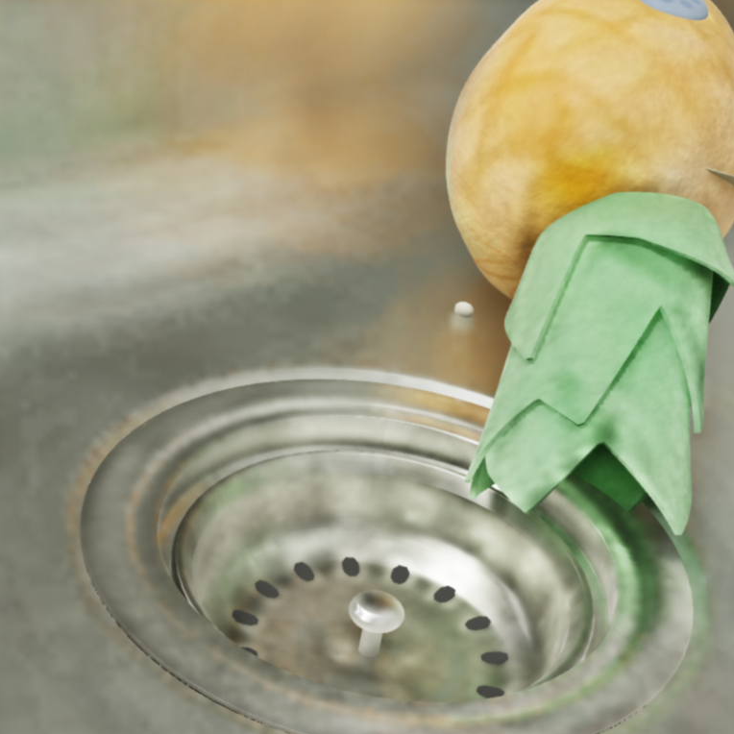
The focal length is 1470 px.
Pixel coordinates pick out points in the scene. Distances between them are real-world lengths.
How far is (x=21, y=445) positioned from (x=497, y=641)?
3.98 inches

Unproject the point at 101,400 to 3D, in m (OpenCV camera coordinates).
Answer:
(-0.053, 0.007, 0.295)

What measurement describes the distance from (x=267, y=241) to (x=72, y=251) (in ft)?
0.172

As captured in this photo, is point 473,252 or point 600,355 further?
point 473,252

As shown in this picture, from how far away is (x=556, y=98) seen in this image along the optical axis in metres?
0.324

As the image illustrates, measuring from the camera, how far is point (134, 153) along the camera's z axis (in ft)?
1.097

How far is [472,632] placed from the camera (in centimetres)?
29.6

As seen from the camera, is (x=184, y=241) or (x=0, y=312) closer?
(x=0, y=312)

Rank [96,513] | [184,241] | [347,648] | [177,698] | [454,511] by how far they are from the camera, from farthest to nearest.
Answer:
1. [184,241]
2. [454,511]
3. [347,648]
4. [96,513]
5. [177,698]

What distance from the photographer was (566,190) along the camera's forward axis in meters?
0.321

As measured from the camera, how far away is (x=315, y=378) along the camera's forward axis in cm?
32.1

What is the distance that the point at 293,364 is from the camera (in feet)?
1.053

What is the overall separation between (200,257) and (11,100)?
0.059m

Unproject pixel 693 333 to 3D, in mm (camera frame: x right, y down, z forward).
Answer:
(66, -7, 296)

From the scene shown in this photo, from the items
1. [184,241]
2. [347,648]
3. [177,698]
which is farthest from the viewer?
[184,241]

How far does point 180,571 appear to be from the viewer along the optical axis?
0.266 m

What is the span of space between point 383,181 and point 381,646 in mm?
142

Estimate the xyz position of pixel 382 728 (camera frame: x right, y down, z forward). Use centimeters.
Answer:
(0.2, 5.6, 22.9)

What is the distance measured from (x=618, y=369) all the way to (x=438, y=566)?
5.8 centimetres

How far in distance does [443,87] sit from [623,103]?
0.091 m

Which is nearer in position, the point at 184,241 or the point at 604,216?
the point at 604,216

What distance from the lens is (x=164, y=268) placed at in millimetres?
334

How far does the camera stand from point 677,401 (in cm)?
28.9
